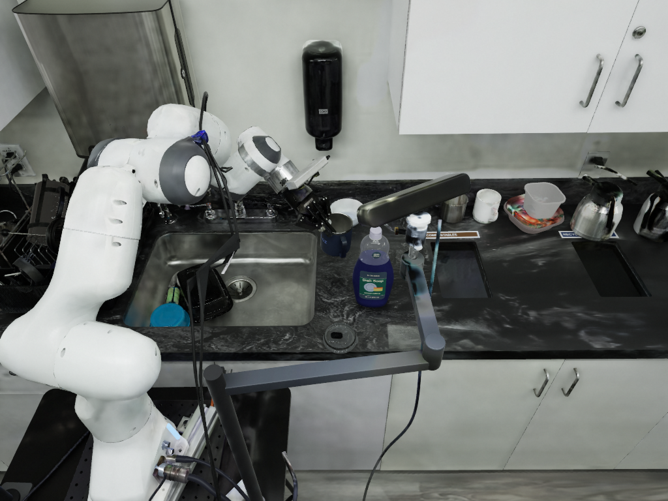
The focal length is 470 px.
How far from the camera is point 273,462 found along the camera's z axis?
3.345ft

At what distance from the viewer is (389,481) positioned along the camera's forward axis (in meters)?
1.816

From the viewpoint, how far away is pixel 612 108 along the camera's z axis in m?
1.061

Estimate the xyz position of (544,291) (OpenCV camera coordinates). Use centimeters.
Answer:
(60.3, 11.7, 135.5)

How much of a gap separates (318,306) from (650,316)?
2.965ft

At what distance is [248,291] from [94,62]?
800 mm

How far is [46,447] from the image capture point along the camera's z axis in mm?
1052

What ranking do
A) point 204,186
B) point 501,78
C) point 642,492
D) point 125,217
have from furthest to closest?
point 642,492
point 501,78
point 204,186
point 125,217

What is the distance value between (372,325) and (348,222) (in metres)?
0.307

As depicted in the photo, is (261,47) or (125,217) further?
(261,47)

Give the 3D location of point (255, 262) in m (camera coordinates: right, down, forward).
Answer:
(-0.275, 0.042, 1.651)

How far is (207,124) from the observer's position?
893 millimetres

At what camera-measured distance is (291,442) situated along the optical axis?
5.219ft

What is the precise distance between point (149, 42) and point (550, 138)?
3.874ft

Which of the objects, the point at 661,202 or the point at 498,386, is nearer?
the point at 498,386

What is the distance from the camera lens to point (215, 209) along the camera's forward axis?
165.3cm

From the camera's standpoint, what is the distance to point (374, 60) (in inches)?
51.78

